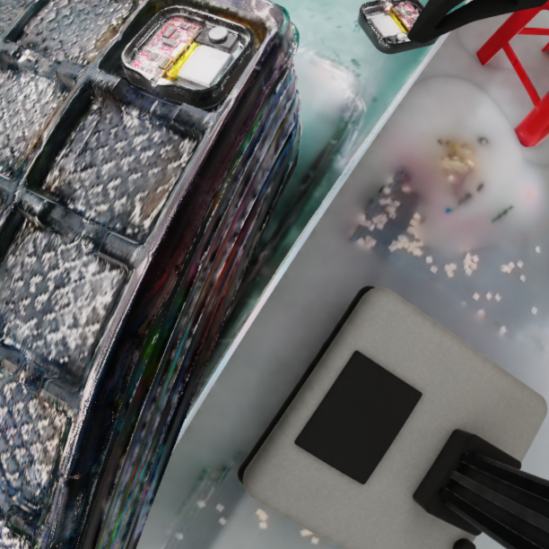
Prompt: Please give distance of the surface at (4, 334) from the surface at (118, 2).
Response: 13.8 centimetres.

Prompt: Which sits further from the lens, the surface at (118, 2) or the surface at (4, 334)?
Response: The surface at (118, 2).

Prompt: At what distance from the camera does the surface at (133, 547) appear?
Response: 19.3 centimetres.

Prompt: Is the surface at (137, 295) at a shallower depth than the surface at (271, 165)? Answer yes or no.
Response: Yes.

